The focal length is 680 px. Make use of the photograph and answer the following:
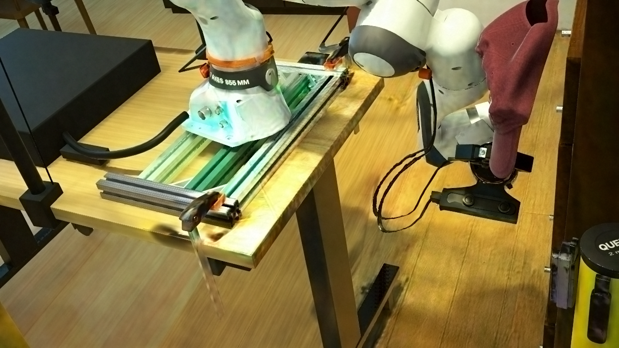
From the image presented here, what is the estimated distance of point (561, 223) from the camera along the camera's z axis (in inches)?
36.90

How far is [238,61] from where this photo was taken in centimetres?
120.9

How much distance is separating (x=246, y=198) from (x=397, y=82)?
1.82 m

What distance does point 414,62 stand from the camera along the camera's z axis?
1033mm

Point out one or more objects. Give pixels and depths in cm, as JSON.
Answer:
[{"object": "maroon hat", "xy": [520, 31], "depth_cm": 95.8}]

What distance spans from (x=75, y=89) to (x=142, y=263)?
913 mm

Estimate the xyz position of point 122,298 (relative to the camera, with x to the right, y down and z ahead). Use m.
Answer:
(-0.595, 0.395, 2.154)

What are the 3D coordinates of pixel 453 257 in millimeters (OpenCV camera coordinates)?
(437, 253, 2062)

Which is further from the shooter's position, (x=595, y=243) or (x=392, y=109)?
(x=392, y=109)

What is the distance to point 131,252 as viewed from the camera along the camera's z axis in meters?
2.32

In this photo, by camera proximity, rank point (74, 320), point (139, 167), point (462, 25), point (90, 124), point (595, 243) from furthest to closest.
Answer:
point (74, 320)
point (90, 124)
point (139, 167)
point (462, 25)
point (595, 243)

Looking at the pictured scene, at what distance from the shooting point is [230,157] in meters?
1.29

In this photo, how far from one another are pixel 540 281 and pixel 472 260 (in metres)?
0.20

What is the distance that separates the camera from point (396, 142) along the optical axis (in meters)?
2.58

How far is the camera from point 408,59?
3.353 ft

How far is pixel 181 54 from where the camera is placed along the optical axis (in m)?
1.77

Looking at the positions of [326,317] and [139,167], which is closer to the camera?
[139,167]

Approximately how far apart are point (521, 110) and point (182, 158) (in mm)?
677
